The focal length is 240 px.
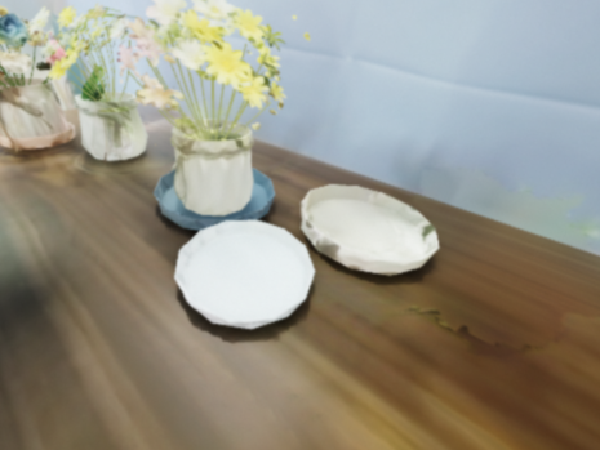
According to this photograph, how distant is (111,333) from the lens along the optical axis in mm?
136

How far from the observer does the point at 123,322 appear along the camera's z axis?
143mm

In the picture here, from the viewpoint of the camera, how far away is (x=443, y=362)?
17.4 cm

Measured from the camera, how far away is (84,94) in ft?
0.954

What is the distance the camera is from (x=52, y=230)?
19.4cm

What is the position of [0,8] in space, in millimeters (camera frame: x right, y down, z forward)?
(-419, -300, 273)

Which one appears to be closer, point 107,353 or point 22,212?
point 107,353

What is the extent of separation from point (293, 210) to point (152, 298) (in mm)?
178

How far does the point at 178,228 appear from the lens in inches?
9.04

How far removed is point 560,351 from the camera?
202mm

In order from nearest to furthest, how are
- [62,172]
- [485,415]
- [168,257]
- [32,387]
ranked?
[32,387] → [485,415] → [168,257] → [62,172]

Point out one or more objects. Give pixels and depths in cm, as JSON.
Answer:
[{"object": "white pot", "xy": [32, 110], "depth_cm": 30.5}, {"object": "pink saucer", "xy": [66, 134], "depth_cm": 34.9}, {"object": "white saucer", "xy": [223, 279], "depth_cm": 18.7}]

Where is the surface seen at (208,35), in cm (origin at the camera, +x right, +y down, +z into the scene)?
(-7.4, -14.1, 17.6)

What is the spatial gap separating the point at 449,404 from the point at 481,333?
0.226 feet

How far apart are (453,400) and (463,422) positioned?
0.034 ft

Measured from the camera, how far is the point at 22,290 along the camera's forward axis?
0.143 m

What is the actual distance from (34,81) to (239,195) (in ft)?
1.457

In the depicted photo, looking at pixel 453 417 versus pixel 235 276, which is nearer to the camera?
pixel 453 417
